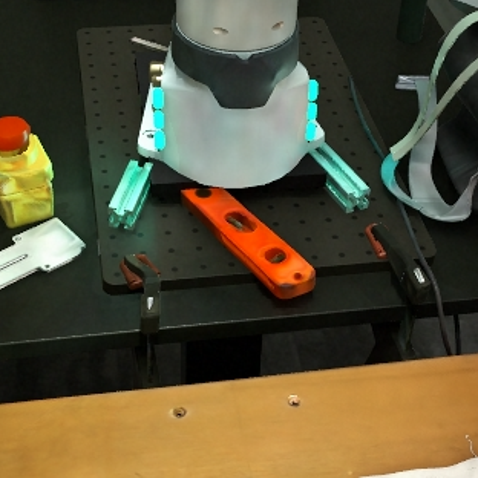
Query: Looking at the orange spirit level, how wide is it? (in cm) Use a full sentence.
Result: In reality, the orange spirit level is 4.0cm wide.
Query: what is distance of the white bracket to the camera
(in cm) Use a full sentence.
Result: In this image, the depth of the white bracket is roughly 95.5cm.
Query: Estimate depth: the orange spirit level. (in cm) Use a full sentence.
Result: The orange spirit level has a depth from the camera of 94.2cm.
